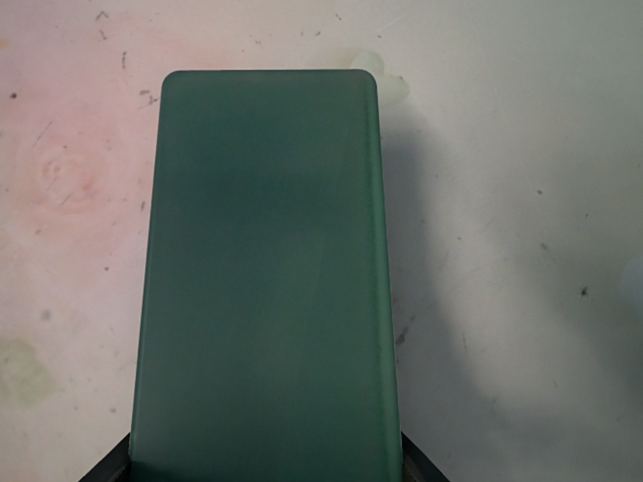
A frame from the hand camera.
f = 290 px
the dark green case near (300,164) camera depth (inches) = 3.6
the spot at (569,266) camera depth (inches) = 5.9
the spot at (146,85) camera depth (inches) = 5.6
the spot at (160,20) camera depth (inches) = 6.0
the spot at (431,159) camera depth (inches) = 6.0
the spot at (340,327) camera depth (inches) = 3.1
